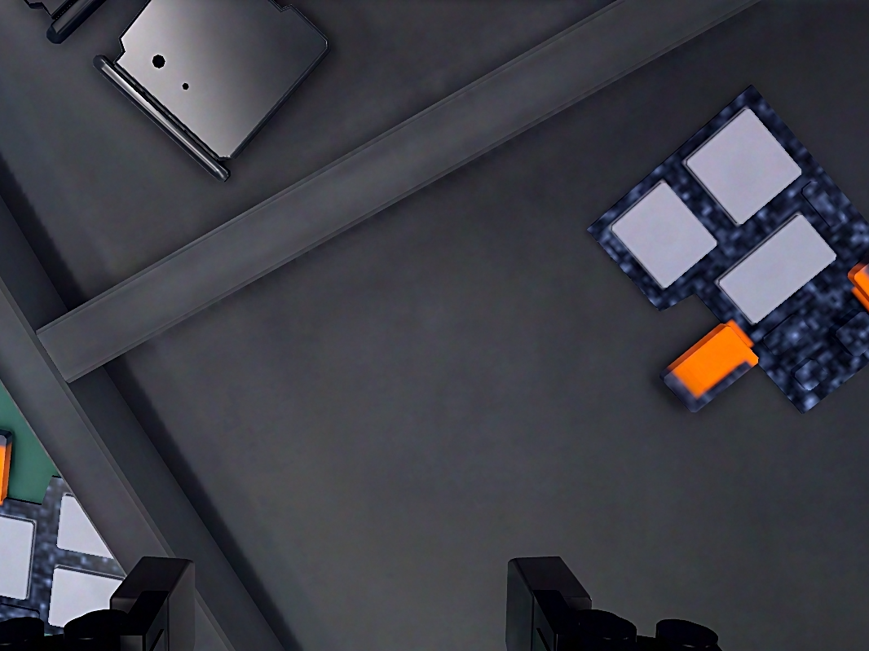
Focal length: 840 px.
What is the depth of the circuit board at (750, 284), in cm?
20.6
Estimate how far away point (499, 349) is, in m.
0.207
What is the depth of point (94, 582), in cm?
23.4
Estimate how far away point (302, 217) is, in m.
0.180
